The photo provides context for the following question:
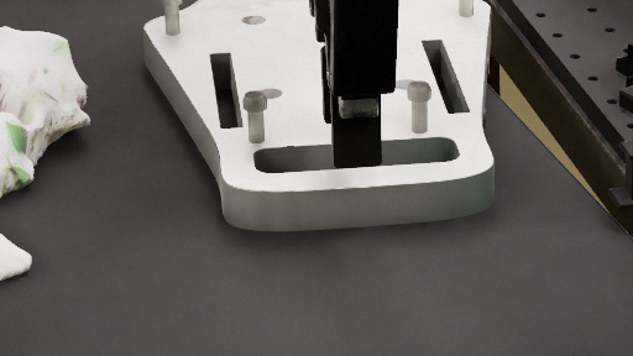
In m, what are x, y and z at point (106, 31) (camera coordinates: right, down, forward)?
(-0.118, -0.083, 1.247)

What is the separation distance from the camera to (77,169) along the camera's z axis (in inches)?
42.78

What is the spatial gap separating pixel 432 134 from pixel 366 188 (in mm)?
64

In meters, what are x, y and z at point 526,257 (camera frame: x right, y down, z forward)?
(0.094, 0.036, 0.993)

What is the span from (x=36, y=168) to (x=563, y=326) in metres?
0.29

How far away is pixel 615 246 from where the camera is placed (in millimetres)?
1000

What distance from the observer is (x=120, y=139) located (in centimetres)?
111.8

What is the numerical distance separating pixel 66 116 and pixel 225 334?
0.679 feet

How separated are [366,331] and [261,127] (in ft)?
0.51

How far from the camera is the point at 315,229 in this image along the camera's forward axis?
1.02 m

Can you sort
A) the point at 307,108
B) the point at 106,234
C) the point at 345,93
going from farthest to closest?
the point at 307,108, the point at 106,234, the point at 345,93

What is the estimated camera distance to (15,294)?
975 mm

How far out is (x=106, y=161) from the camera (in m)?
1.09

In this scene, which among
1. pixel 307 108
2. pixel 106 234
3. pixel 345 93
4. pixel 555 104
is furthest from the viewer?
pixel 555 104

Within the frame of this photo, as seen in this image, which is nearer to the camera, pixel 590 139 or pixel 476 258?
pixel 476 258

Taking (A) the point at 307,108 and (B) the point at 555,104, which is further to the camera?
(B) the point at 555,104

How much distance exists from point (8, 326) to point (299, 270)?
133 mm

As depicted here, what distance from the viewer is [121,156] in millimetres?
1099

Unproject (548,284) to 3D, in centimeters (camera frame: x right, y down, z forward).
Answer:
(10.2, 4.7, 97.0)

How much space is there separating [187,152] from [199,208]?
0.06m

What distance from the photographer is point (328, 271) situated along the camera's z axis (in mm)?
986

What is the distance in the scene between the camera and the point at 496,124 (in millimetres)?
1122

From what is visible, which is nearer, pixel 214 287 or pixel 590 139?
pixel 214 287
